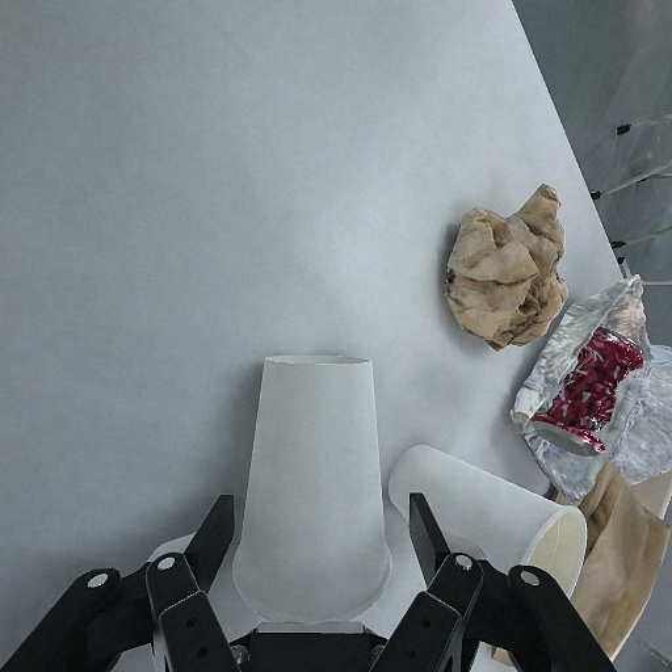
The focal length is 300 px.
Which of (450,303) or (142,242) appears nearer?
(142,242)

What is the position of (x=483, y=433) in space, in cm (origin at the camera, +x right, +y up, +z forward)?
(14.2, -9.4, 29.0)

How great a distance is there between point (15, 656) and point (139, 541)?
0.084 metres

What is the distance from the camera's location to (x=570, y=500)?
315mm

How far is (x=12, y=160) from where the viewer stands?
4.40 inches

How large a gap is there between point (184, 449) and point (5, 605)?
0.291ft

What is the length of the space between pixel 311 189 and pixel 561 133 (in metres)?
0.272

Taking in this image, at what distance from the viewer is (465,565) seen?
0.326 ft

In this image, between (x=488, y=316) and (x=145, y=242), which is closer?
(x=145, y=242)

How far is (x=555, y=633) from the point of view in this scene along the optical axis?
0.258ft

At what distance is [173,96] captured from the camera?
0.436 ft

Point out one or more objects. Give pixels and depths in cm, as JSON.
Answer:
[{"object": "red can", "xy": [565, 428], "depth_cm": 27.8}, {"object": "white paper cup", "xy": [326, 546], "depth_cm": 12.3}, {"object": "crumpled brown paper", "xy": [502, 289], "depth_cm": 20.5}]

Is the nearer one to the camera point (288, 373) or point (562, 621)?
point (562, 621)

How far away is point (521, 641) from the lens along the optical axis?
0.091m

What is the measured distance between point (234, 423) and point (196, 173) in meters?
0.127

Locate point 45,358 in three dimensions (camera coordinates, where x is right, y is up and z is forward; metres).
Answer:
(-0.119, -0.009, 0.124)

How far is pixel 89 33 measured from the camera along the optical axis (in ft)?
0.384

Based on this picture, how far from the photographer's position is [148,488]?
151mm
